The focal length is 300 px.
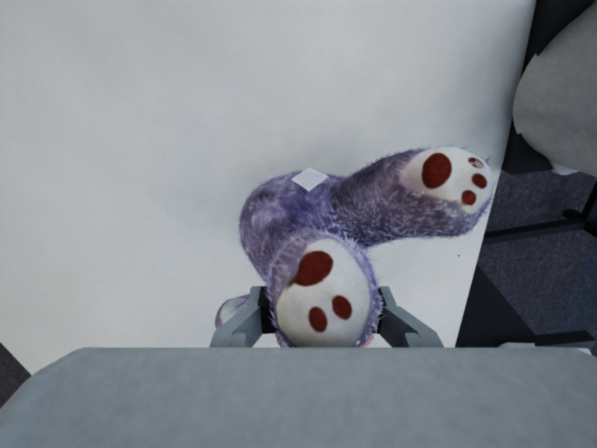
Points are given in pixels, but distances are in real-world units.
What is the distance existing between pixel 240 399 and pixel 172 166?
0.324m

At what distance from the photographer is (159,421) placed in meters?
0.085

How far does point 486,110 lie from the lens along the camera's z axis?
0.327 m

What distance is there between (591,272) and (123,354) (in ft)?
6.497

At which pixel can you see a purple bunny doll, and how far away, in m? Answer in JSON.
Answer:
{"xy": [305, 218], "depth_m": 0.208}

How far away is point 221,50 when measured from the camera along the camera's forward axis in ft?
0.973

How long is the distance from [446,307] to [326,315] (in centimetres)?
44.4

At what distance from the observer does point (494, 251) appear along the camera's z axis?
53.44 inches

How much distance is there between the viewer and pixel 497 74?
12.16 inches

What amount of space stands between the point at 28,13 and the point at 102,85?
79 mm

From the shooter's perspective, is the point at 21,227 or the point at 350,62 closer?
the point at 350,62

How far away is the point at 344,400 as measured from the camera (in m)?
0.091

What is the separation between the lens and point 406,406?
89 millimetres

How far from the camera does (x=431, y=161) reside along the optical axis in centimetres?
15.7

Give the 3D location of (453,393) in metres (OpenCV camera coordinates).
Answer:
(0.048, 0.052, 0.092)

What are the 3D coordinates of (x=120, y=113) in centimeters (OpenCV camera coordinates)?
(-19.5, -12.2, 32.7)

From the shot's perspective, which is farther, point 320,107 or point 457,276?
point 457,276

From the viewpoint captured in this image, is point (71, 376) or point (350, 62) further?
point (350, 62)
